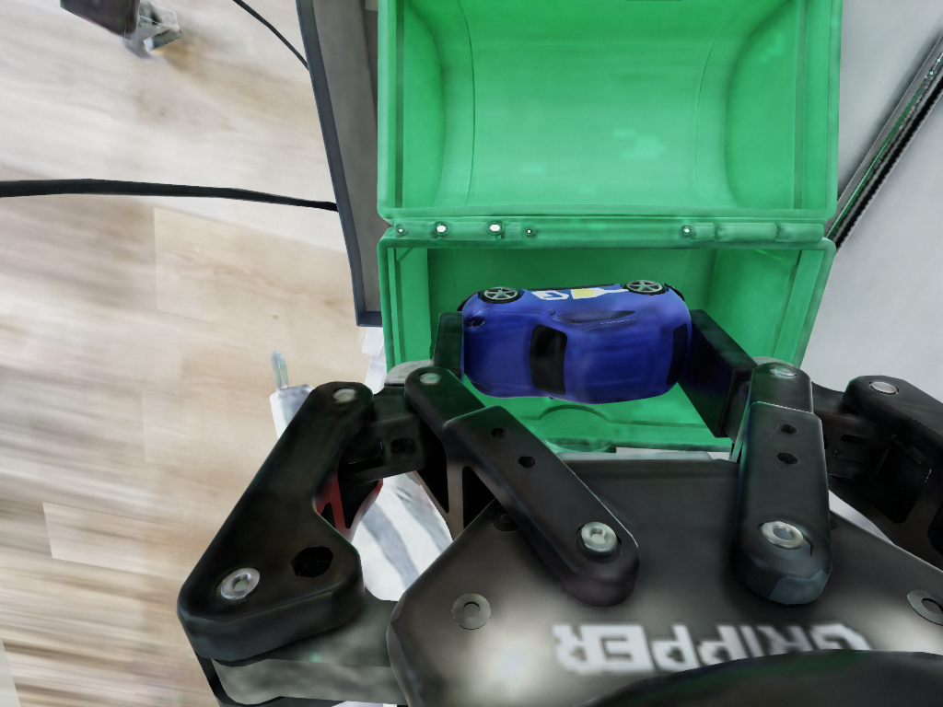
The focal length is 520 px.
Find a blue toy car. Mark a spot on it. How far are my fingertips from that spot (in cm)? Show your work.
Where the fingertips would meet: pixel (565, 329), depth: about 16.9 cm
Blue toy car: pixel (610, 324), depth: about 14.0 cm
Ahead = object depth - fingertip depth = 14.0 - 16.9 = -2.9 cm
Right of the fingertips: about 0.7 cm
Down from the fingertips: about 0.0 cm
Distance = sqrt(ahead^2 + right^2 + down^2) = sqrt((-2.9)^2 + 0.7^2 + 0.0^2) = 3.0 cm
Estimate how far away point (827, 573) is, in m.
0.068
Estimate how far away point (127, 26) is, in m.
0.592
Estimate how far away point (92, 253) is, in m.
0.865
